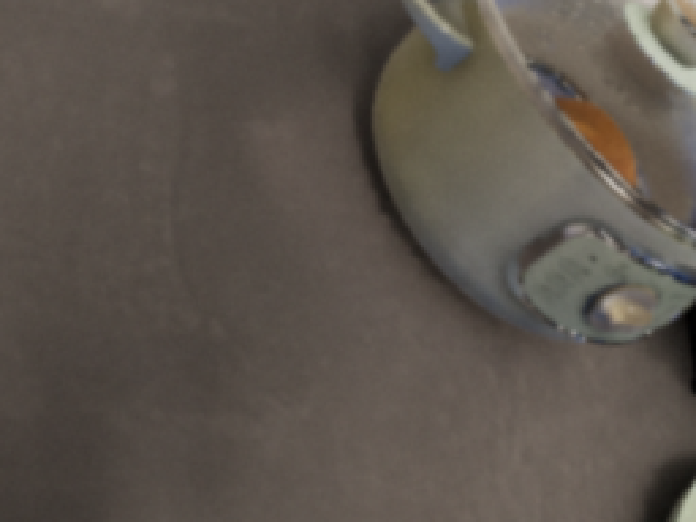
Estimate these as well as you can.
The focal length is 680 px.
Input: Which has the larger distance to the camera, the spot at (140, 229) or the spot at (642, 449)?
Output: The spot at (642, 449).
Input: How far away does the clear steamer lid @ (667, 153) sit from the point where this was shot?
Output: 30.7 centimeters.
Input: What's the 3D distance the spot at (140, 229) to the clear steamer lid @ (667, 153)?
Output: 26.4 centimeters.
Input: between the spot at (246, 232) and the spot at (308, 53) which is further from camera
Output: The spot at (308, 53).
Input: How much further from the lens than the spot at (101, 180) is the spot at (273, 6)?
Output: 12.9 centimeters.
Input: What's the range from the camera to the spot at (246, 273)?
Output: 34.5 centimeters.
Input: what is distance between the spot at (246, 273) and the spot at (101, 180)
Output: 8.8 centimeters.
